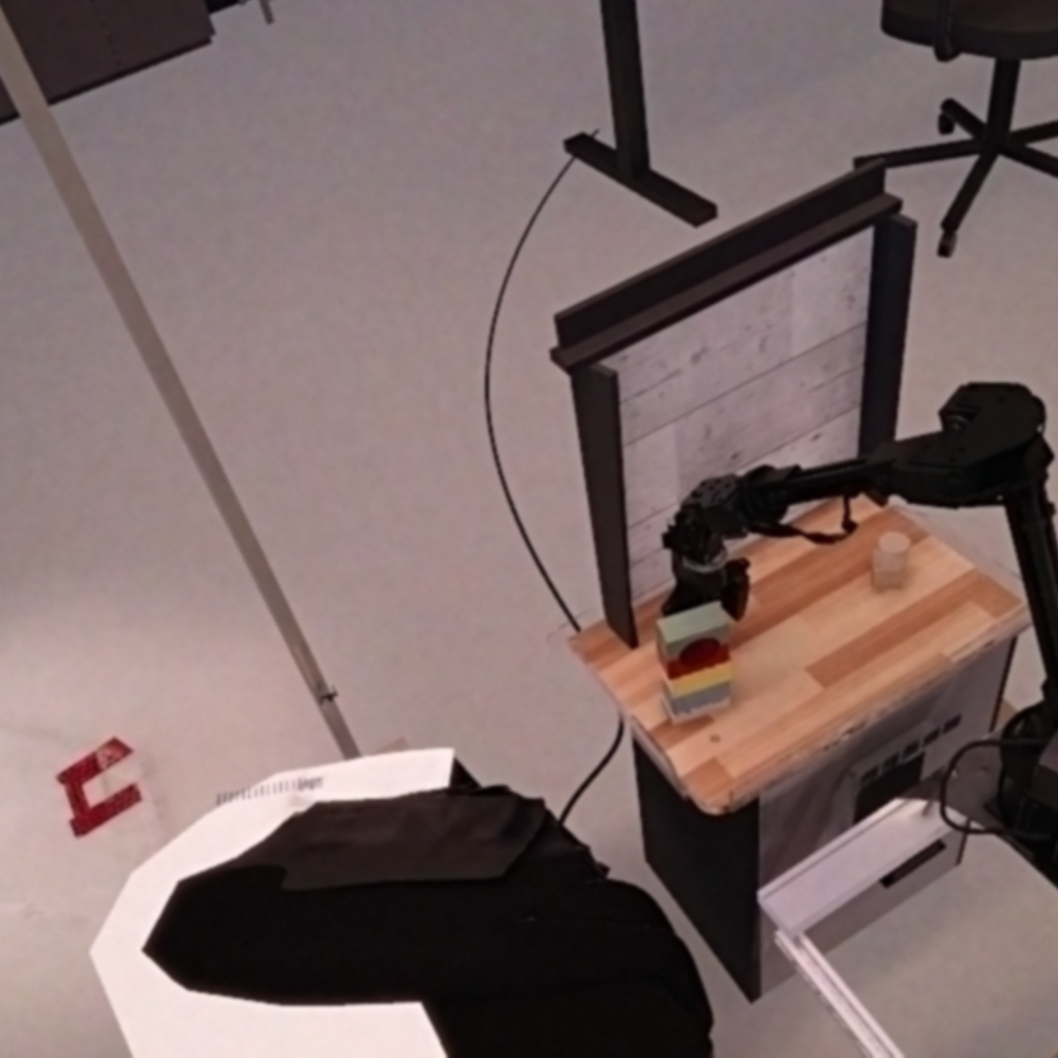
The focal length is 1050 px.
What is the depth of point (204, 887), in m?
1.04
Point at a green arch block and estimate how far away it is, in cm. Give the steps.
Location: (687, 624)
Edge pixels: (658, 643), (727, 620)
Span in pixels = sqrt((727 - 658)^2 + (643 - 620)^2) = 73 px
True span ≈ 6.5 cm
Depth = focal length * true span / span in pixels = 1050 * 6.5 / 73 = 93.5 cm
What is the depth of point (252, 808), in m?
1.12
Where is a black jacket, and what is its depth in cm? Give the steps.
Location: (487, 870)
Edge pixels: (181, 880), (664, 913)
Span in pixels = sqrt((664 - 181)^2 + (913 - 880)^2) = 484 px
True span ≈ 47.9 cm
Depth = focal length * true span / span in pixels = 1050 * 47.9 / 484 = 103.9 cm
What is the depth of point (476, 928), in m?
0.95
